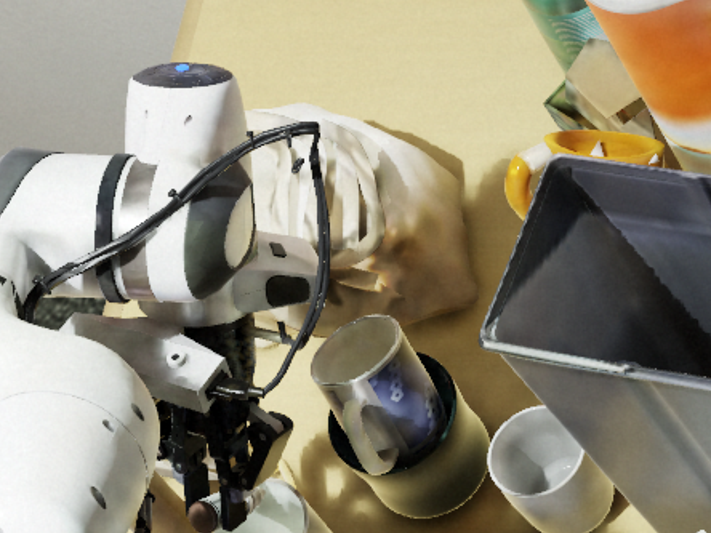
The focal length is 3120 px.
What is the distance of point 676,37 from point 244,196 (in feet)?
1.219

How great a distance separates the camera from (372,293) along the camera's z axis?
2.469 metres

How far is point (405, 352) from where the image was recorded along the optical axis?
7.631ft

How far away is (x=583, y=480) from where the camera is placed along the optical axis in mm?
2295

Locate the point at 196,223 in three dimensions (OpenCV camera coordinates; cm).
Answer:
(-10.3, -2.8, 202.3)

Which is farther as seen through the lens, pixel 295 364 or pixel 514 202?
pixel 295 364

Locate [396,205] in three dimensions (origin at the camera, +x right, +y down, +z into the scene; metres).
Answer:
(0.032, -0.048, 2.469)

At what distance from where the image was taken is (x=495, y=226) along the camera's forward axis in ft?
8.293

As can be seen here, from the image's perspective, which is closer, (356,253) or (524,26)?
(356,253)

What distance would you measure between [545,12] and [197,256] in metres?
0.520

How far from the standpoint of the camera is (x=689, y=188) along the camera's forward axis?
2.052m

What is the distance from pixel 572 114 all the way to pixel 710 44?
0.251m

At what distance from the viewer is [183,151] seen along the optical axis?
2.055m

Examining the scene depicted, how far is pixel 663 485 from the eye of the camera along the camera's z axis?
2172 millimetres

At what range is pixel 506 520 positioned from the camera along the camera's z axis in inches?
93.82

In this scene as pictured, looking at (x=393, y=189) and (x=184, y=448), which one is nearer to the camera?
(x=184, y=448)

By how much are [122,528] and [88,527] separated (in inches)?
1.68

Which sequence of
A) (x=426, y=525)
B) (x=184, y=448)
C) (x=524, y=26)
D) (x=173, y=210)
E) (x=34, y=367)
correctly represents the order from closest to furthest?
(x=34, y=367) → (x=173, y=210) → (x=184, y=448) → (x=426, y=525) → (x=524, y=26)

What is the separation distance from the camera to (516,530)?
237.5 centimetres

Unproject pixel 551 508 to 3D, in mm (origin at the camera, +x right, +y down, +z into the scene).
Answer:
(145, 178, 2299)

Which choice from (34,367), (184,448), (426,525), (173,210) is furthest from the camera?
(426,525)

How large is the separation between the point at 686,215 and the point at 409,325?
466mm

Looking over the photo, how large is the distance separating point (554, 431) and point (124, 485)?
0.604m
